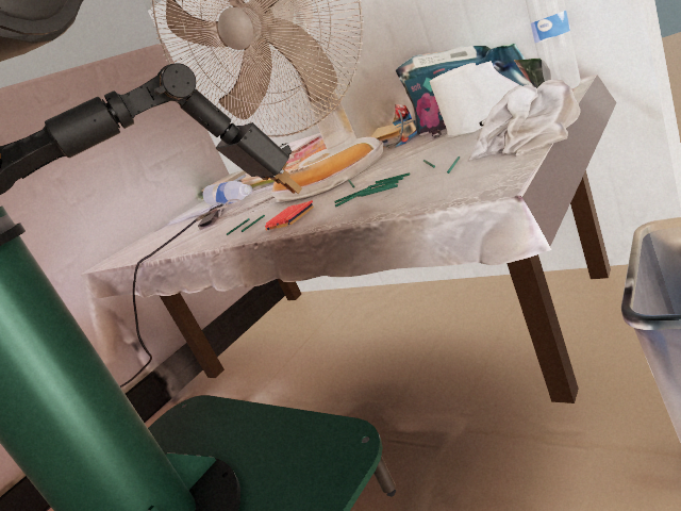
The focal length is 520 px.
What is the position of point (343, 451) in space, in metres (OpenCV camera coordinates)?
(0.004, 0.258, 0.682)

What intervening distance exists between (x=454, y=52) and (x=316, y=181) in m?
0.433

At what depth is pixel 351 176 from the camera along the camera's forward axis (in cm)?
113.7

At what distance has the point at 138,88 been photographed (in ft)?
2.647

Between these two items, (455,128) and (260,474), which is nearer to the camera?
(260,474)

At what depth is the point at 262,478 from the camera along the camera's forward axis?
697mm

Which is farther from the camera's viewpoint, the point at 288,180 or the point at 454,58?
the point at 454,58

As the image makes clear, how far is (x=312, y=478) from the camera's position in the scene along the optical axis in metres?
0.660

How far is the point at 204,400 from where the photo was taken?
95.3cm

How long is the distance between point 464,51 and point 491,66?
114 millimetres

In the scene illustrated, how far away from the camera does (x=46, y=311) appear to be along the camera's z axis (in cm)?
55.2

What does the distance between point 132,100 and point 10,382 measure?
465mm

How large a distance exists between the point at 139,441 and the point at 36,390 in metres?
0.140

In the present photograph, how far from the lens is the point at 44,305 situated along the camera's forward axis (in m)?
0.552

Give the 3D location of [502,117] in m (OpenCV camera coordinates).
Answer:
(0.271, -0.230, 0.865)

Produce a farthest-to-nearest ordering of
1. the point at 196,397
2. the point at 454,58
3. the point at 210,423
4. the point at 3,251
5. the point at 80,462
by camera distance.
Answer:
the point at 454,58, the point at 196,397, the point at 210,423, the point at 80,462, the point at 3,251

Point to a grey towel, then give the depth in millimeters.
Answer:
(540, 115), 823 millimeters

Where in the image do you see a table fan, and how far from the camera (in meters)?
(256,36), 1.078 meters

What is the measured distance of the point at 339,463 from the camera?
664 millimetres

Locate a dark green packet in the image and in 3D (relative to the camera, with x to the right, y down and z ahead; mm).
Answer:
(532, 64), at (394, -392, 1062)
